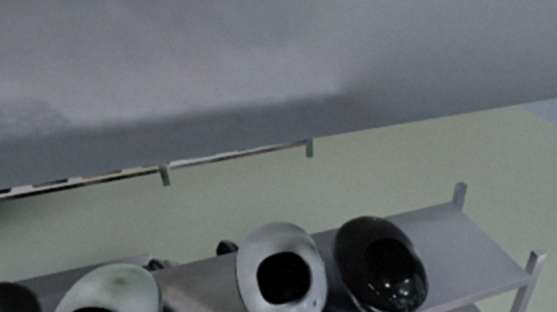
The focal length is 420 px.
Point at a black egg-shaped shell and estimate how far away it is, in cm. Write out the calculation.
Location: (385, 290)
Opposite edges: (344, 286), (417, 250)
Size in pixels = sqrt((417 - 344)^2 + (286 - 250)^2) = 81 px
Real size ≈ 30.5 cm
Depth = focal length * real size / size in pixels = 420 * 30.5 / 81 = 158.1 cm
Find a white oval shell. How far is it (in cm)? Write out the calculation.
Location: (278, 271)
Opposite edges: (239, 291), (325, 269)
Size in pixels = sqrt((325 - 239)^2 + (291 - 269)^2) = 89 px
Real size ≈ 31.2 cm
Depth = focal length * real size / size in pixels = 420 * 31.2 / 89 = 147.2 cm
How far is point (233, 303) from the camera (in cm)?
160.3
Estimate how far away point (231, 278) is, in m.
1.713
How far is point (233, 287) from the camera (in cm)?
167.1
